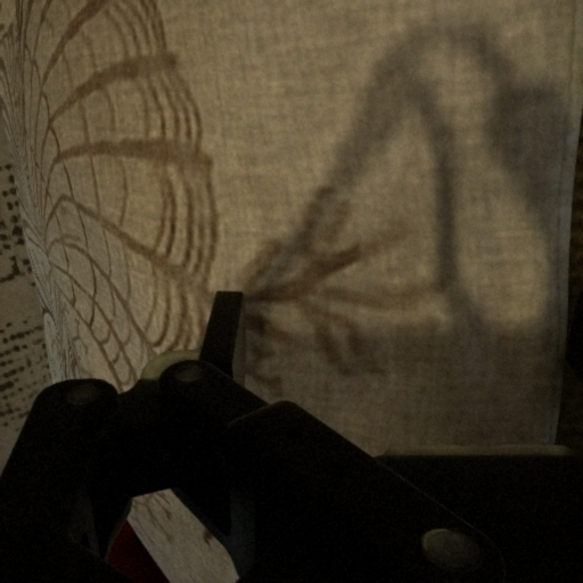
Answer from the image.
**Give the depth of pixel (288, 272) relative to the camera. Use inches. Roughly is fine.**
~6 in

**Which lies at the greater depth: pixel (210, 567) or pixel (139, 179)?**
Pixel (210, 567)

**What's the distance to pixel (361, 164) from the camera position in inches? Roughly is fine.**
~6 in

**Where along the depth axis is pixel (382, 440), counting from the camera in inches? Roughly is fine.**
~6 in

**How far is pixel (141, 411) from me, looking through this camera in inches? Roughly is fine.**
~4 in

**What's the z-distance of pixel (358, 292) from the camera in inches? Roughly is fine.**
~6 in

